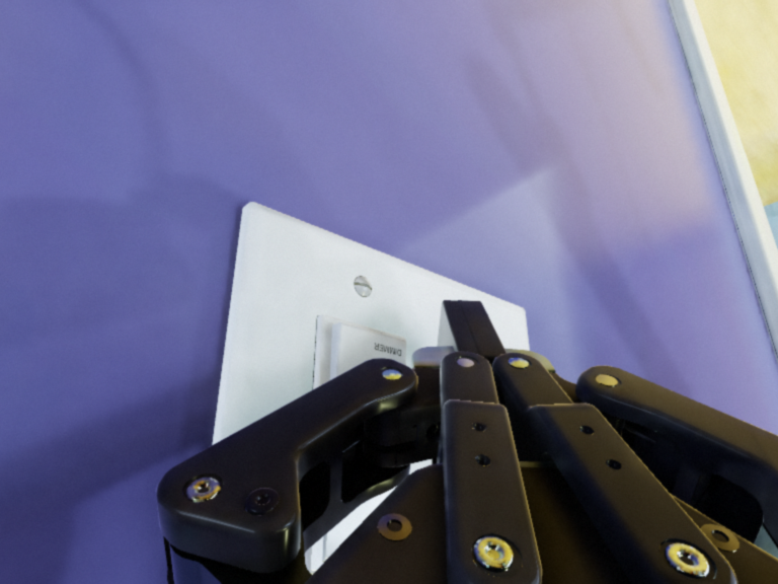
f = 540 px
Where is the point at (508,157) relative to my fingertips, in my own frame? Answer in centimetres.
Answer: right: 4.0 cm / up: 3.5 cm / forward: 11.8 cm
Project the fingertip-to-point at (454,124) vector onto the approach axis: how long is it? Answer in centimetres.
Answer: 10.2 cm
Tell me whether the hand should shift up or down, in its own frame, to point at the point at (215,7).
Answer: up
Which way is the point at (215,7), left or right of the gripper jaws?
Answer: left
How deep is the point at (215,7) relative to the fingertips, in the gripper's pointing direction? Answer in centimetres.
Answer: 4.4 cm
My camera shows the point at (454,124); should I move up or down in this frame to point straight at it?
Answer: up
